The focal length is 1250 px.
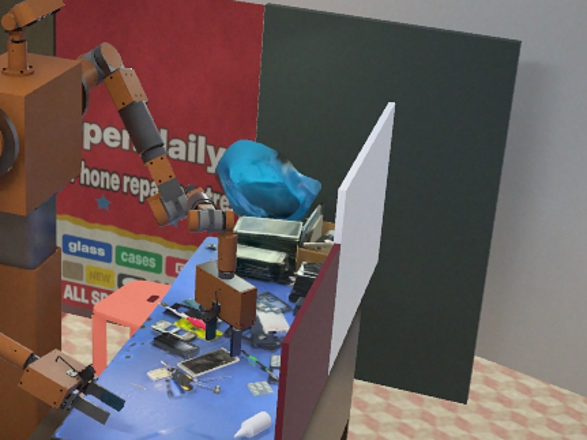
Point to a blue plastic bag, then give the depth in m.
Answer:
[258,175], 3.677 m

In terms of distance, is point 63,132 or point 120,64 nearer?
point 63,132

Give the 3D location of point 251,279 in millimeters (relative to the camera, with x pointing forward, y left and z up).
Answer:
(3094, 105, -148)

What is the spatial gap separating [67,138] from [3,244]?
267mm

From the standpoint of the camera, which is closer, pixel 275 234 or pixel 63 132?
pixel 63 132

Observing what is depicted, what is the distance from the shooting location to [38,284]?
270.4cm

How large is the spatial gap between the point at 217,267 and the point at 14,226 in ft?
1.455

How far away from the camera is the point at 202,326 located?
9.265ft

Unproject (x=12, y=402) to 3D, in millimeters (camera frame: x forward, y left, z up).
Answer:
(2825, 635, -413)

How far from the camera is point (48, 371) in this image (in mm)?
2299

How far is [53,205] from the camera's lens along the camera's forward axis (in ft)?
8.954

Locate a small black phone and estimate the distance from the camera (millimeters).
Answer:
(176,343), 2751 millimeters

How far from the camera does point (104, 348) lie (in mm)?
3481

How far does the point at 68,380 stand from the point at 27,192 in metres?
0.442

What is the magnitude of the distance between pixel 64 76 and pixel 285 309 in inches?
30.17

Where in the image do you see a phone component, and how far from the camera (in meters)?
(207, 360), 2.711 meters

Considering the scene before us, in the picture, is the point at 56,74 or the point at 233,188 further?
the point at 233,188

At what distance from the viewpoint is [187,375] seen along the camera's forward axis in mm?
2607

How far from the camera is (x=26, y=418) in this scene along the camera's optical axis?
111.50 inches

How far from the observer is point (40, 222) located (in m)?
2.677
